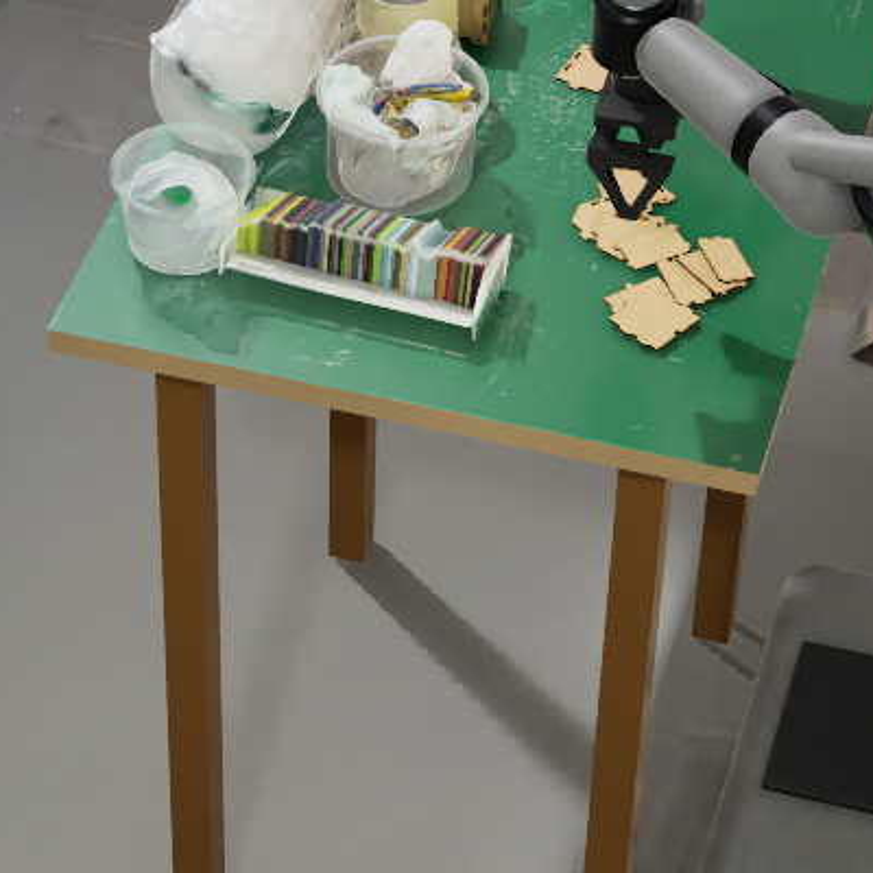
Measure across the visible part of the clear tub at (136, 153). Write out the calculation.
True span ≈ 13.1 cm
Opposite edges: (182, 122), (182, 274)
Span in pixels = 274 - 122 = 152 px
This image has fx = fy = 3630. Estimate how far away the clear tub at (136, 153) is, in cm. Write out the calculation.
Depth = focal length × true span / span in pixels = 3630 × 13.1 / 152 = 312.8 cm
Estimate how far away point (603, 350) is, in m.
2.94
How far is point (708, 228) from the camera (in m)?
3.05
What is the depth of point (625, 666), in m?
3.17
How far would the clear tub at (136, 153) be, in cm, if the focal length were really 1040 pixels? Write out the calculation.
Depth = focal length × true span / span in pixels = 1040 × 13.1 / 152 = 89.6 cm
